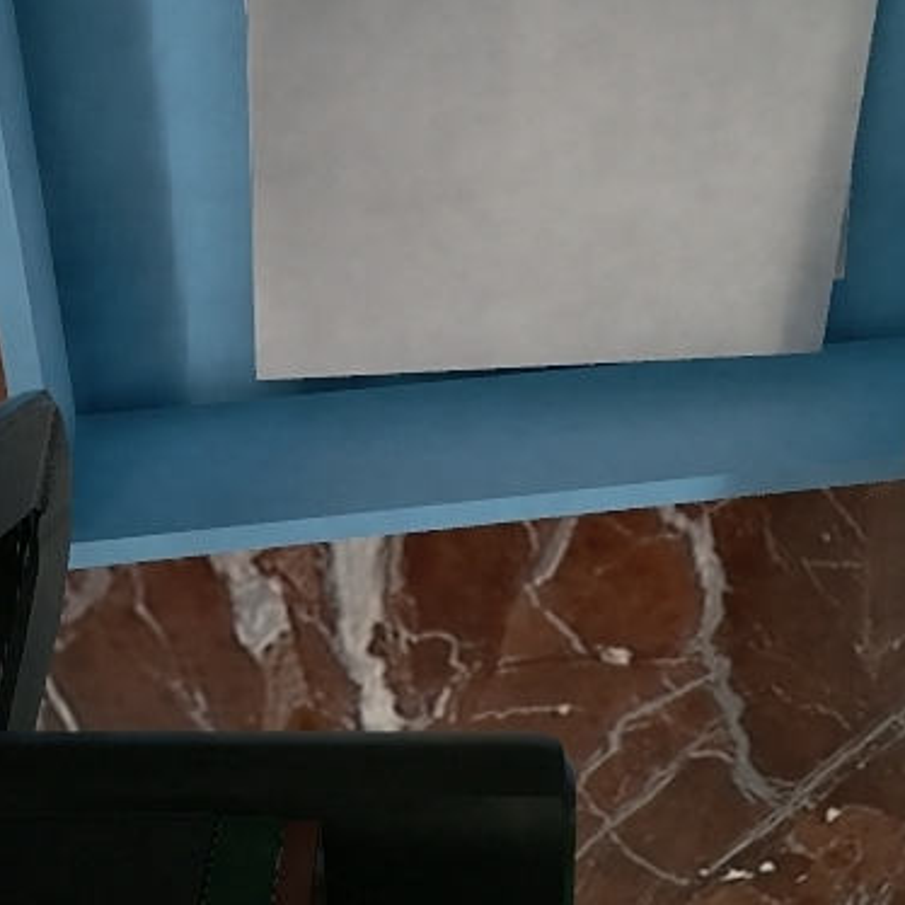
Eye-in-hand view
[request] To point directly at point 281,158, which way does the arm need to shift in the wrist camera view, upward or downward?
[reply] Up
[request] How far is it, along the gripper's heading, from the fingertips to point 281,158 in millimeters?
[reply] 43mm
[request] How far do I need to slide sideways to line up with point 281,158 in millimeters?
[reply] Left 26mm
